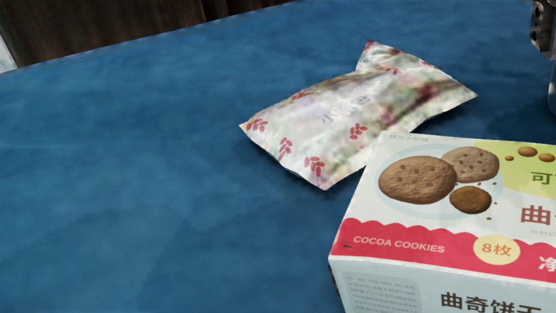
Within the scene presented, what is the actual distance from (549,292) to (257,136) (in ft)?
0.734

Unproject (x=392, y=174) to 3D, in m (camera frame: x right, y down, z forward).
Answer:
(0.061, 0.010, 0.319)

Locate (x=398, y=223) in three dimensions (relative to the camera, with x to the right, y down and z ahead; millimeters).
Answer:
(59, 33, 292)

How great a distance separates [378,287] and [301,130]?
0.472 feet

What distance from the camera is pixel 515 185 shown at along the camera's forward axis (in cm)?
30.0

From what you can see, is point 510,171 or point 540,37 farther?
point 540,37

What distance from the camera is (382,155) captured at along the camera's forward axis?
1.089 feet

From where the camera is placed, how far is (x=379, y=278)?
28.4cm

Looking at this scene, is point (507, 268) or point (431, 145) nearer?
point (507, 268)

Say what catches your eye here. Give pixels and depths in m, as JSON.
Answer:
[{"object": "cream snack bag", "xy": [337, 119], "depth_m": 0.403}]

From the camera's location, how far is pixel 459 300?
27.6 cm

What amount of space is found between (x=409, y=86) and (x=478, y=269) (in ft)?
0.621

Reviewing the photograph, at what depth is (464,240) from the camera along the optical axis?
27.7cm

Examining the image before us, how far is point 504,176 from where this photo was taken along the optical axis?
30.6 centimetres

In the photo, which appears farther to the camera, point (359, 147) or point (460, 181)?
point (359, 147)

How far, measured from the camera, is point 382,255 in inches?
10.95

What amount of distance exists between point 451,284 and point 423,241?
0.023 metres

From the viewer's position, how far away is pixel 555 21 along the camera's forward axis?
14.02 inches
